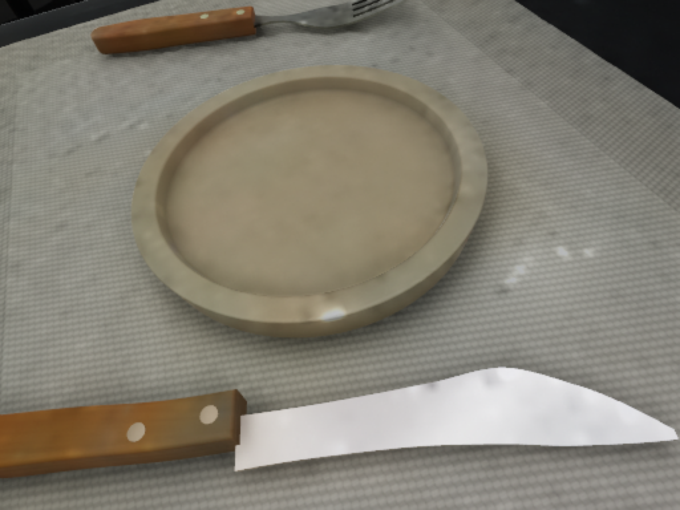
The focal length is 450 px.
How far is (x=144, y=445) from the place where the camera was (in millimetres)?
114

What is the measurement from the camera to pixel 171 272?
0.466ft

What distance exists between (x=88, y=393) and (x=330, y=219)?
0.308 feet

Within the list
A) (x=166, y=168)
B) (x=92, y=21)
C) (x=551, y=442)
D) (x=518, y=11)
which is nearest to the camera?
(x=551, y=442)

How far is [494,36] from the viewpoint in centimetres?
23.2

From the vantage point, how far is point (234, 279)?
14.7 centimetres

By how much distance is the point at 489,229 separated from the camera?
16.0 cm

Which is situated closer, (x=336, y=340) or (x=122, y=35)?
(x=336, y=340)

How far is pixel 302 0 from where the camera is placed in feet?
0.91

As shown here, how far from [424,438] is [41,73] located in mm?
282

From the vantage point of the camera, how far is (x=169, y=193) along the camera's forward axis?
6.78 inches

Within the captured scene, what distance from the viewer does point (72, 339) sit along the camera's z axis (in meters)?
0.15

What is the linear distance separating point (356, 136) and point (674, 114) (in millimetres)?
130

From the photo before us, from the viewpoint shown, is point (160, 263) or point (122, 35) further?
point (122, 35)

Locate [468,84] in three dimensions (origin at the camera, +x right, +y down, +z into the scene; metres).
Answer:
(0.060, -0.079, 0.211)

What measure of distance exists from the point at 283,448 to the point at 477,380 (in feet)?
0.18

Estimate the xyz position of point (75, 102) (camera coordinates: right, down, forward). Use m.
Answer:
(-0.138, -0.079, 0.237)
